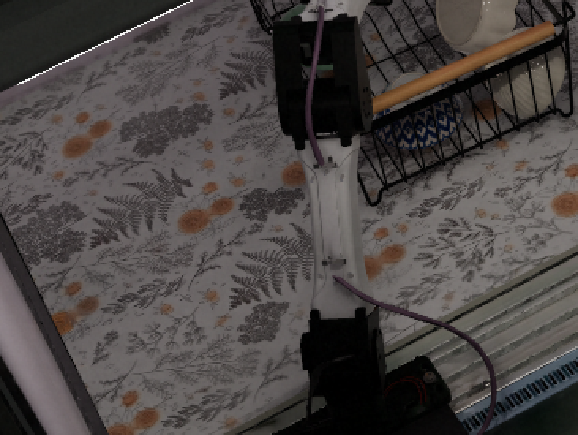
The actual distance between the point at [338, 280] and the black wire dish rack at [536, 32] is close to 0.42 m.
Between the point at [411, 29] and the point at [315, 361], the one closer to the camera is the point at [315, 361].
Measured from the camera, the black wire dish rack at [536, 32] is 2.15 m away.
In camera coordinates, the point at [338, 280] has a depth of 1.96 m.
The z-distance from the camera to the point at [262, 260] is 2.28 m.
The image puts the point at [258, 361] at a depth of 2.18 m.
